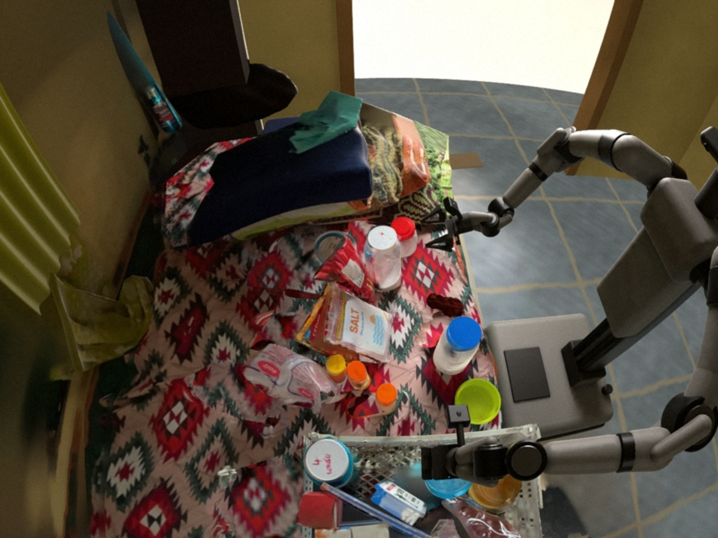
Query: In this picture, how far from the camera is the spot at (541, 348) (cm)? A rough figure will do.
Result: 128
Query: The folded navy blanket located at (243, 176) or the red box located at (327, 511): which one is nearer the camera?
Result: red box
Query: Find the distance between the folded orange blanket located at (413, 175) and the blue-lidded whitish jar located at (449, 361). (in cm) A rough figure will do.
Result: 56
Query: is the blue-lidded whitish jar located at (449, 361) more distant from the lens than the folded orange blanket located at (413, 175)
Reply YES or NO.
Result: NO
